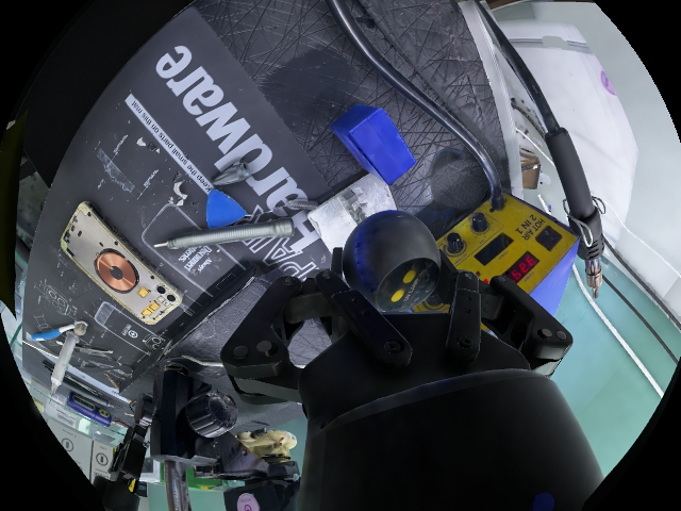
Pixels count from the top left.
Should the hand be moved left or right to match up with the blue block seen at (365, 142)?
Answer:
left
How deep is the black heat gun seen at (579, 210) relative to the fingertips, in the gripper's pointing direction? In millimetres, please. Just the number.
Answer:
13
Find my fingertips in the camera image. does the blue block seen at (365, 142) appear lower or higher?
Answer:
higher
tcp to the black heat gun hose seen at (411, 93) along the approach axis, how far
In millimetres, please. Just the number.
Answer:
41
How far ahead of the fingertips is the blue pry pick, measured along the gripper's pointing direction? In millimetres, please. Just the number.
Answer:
31
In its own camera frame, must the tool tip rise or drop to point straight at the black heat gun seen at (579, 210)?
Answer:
up
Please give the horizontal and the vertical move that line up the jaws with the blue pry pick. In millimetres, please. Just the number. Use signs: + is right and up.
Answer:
(-135, 26)
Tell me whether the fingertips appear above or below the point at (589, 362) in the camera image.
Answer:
above
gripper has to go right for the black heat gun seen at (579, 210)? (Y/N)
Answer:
Y
